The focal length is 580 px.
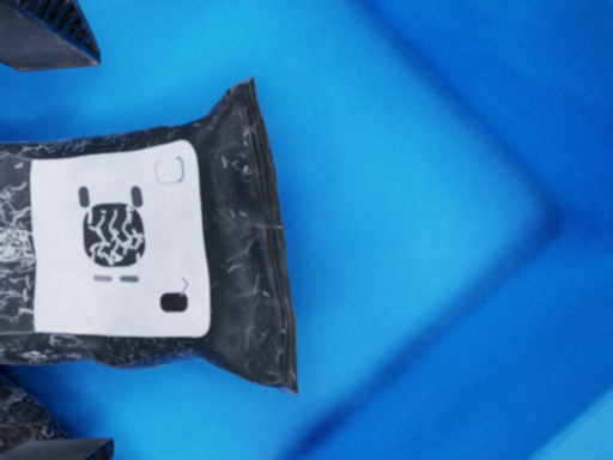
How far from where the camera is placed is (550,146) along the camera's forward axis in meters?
0.166

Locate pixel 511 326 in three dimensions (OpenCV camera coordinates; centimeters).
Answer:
(5.7, 2.7, 15.9)

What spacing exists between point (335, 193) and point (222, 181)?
0.045m

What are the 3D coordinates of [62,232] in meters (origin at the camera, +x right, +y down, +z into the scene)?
(-0.078, 0.001, 0.184)

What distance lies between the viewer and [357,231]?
19.5cm

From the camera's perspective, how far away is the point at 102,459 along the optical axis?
0.158 metres

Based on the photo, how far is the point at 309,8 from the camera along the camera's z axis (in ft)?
0.651

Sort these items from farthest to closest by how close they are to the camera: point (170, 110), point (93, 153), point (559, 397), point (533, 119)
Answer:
point (170, 110)
point (93, 153)
point (533, 119)
point (559, 397)

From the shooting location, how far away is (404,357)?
7.56 inches

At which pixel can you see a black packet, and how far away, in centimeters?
(117, 295), 17.7 centimeters

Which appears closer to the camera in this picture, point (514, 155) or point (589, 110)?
point (589, 110)

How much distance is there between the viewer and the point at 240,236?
0.548 feet

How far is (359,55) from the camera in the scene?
0.196 m

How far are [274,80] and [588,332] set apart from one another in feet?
0.414

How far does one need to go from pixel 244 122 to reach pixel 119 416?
0.378 ft

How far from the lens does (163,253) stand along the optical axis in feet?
0.566

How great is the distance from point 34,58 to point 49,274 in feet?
0.220

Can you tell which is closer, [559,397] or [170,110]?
[559,397]
